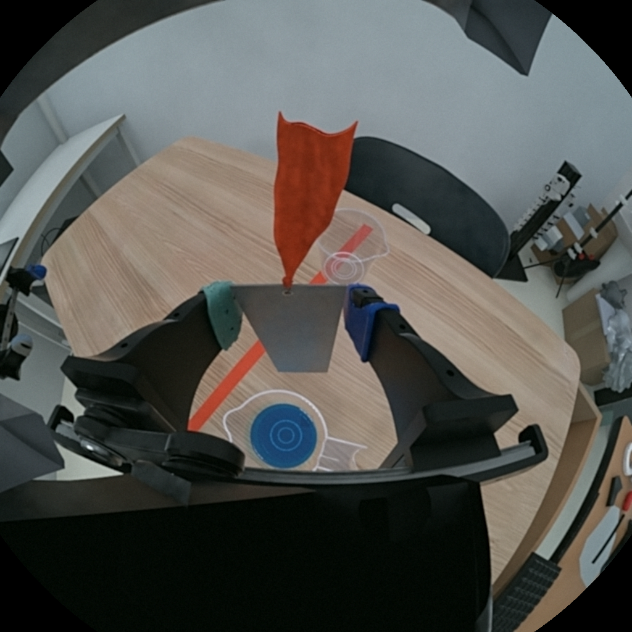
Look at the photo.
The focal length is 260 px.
Tell me how far into the scene the orange tape @ (213, 403) sits, measured from the camera. Reply in plain English.

Measured from the camera, the orange tape @ (213, 403) is 31.9cm away.

How far is the grey metal plate @ (305, 325) from where the picture was taken? Reply in plain English.

From the viewpoint of this photo, the grey metal plate @ (305, 325) is 12.7cm away.

Which of pixel (123, 392) and pixel (244, 268) is at the front, depth-wise? Reply in plain English.

Between pixel (123, 392) and pixel (244, 268), the lens is nearest to pixel (123, 392).

Identify the one closer to the camera: pixel (281, 359) or pixel (458, 320). Reply in plain English.

Of pixel (281, 359) and pixel (458, 320), the lower depth value goes to pixel (281, 359).

For this image, determine the depth of pixel (410, 321). Reply in plain English.

The camera is separated from pixel (410, 321) by 37.2cm.

Depth of pixel (450, 261) from the viewer? Reply in plain English.

Pixel (450, 261) sits 42.1cm from the camera.

How far back from the lens is pixel (145, 286)? Reply in plain English.

From the lens, pixel (145, 286) is about 39.2cm away.

